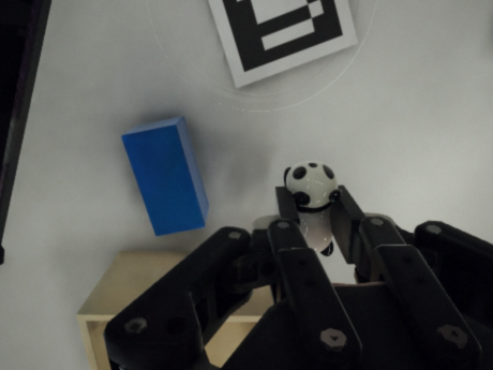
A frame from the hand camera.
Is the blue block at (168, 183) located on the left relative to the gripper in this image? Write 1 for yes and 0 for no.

1

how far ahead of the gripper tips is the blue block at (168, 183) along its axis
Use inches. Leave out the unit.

0.7

